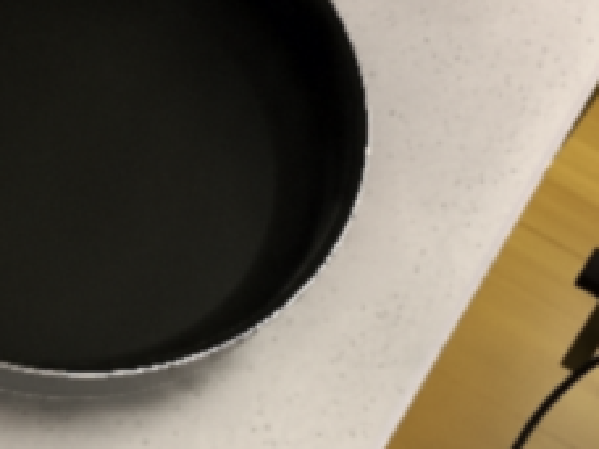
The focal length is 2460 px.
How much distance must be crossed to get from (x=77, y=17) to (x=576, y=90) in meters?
0.253

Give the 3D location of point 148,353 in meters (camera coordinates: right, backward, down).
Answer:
(-0.069, -1.126, 0.059)

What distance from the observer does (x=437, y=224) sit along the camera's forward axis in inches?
46.97

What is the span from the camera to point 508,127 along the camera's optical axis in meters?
1.228

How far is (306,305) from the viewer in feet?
3.797

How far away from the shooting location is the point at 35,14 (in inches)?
47.29

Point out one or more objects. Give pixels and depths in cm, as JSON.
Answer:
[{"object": "black frying pan", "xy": [122, 179], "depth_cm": 116.6}]

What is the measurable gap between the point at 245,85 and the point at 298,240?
91 mm

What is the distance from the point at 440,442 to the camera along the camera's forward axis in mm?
2106

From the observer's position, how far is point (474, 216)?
1199 mm

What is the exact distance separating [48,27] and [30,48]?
16 millimetres

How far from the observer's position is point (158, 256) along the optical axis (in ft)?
3.776

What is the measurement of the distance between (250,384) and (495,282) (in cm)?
107.8

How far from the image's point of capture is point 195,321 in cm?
113.9

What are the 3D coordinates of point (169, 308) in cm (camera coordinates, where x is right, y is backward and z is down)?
(-6.0, -113.9, 3.9)
